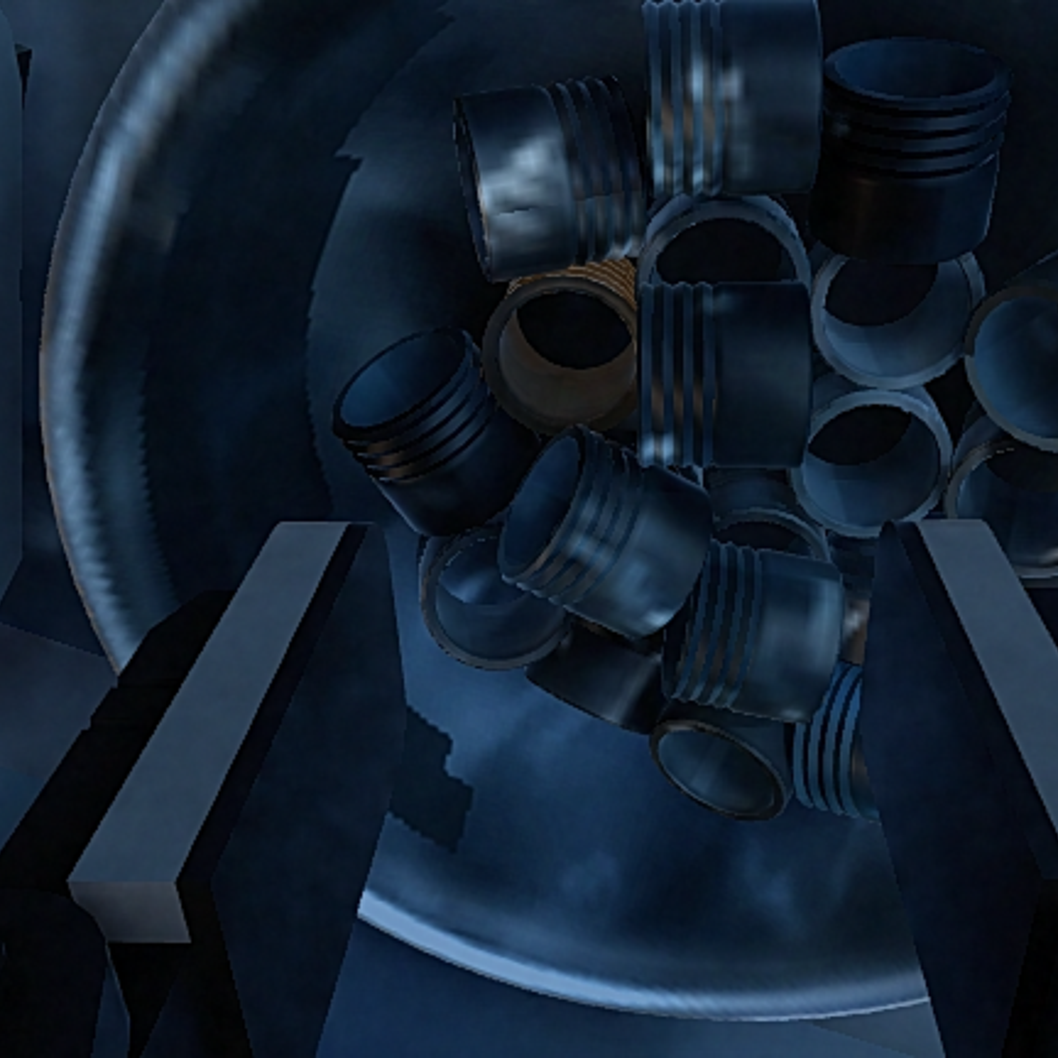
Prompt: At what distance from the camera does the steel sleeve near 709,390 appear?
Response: 16.6 cm.

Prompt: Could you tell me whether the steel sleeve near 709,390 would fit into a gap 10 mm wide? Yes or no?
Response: No.

